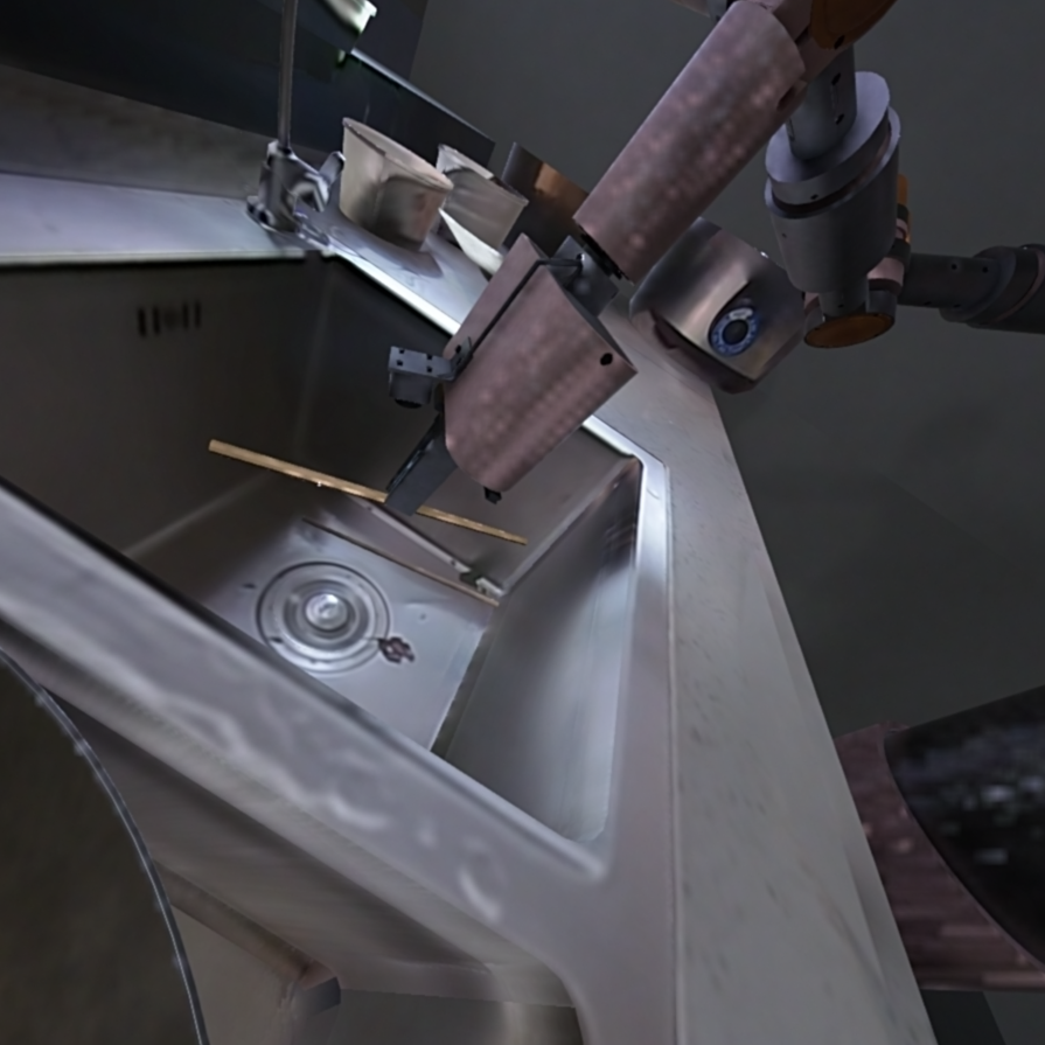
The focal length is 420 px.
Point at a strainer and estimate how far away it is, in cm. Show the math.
Location: (315, 613)
Endpoints: (274, 610), (373, 610)
Span in the image = 373 - 274 = 99 px
Physical span ≈ 8.2 cm
Depth = focal length · physical span / span in the image = 420 · 8.2 / 99 = 34.8 cm
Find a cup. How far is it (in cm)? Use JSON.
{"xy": [376, 194], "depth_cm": 40.6}
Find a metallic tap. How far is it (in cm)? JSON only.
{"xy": [269, 197], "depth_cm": 31.5}
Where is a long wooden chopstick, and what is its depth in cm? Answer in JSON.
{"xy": [288, 471], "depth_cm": 28.0}
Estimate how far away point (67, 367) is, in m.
0.218
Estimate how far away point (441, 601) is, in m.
0.434
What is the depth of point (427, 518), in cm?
46.9
